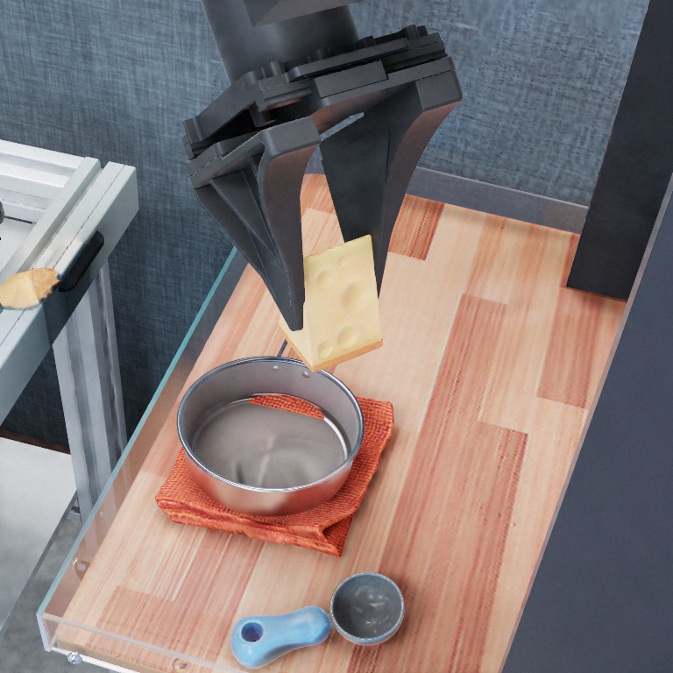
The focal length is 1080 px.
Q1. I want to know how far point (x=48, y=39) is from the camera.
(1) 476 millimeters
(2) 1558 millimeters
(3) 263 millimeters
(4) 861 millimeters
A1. (4) 861 millimeters

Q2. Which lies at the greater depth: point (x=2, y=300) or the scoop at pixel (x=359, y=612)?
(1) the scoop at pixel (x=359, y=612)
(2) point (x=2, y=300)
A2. (2) point (x=2, y=300)

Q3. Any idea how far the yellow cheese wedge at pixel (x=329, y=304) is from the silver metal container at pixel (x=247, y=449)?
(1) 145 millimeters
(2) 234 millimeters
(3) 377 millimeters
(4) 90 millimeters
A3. (1) 145 millimeters

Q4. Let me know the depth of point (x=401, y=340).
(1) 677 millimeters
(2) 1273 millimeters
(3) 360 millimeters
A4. (1) 677 millimeters

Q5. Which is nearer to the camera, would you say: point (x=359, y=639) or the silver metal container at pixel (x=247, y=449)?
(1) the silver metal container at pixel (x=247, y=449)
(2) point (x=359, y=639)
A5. (2) point (x=359, y=639)

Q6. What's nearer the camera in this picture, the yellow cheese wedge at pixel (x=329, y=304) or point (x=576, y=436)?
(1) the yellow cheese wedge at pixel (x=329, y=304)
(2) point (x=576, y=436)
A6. (1) the yellow cheese wedge at pixel (x=329, y=304)

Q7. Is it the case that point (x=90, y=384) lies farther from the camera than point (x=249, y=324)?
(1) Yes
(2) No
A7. (1) Yes

